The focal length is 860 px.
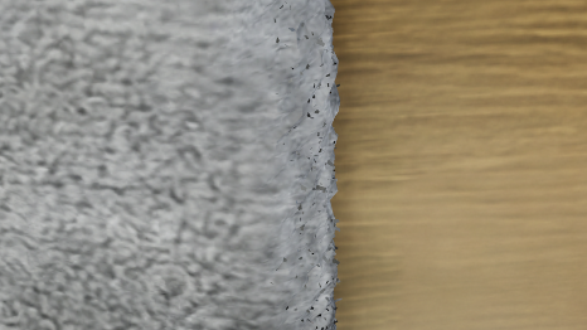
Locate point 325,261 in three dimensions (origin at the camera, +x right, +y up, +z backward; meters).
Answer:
(0.006, -0.017, -0.153)

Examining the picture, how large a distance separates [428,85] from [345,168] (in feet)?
0.073

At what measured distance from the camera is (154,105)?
128mm

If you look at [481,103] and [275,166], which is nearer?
[275,166]

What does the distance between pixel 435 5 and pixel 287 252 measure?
4.9 cm

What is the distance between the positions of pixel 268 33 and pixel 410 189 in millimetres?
54

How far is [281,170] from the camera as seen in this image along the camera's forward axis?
0.452ft

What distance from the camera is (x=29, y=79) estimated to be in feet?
0.423

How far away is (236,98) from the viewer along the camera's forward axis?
5.01 inches

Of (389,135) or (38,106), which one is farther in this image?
(389,135)

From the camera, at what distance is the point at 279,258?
14.7 cm

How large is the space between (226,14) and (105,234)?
4.8cm

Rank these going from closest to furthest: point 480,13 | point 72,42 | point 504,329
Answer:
point 72,42
point 480,13
point 504,329

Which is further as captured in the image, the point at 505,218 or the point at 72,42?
the point at 505,218

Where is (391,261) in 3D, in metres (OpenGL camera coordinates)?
(0.019, -0.019, -0.172)

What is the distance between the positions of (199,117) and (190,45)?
0.013 meters

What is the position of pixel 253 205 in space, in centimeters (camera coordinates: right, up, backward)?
(-0.6, -0.7, -14.0)

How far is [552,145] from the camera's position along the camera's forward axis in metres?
0.161

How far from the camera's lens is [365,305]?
0.582ft

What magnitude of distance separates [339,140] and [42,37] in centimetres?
5.9

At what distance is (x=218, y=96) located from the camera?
12.6cm

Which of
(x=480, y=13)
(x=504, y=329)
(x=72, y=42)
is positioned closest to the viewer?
(x=72, y=42)

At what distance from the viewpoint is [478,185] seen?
0.165m
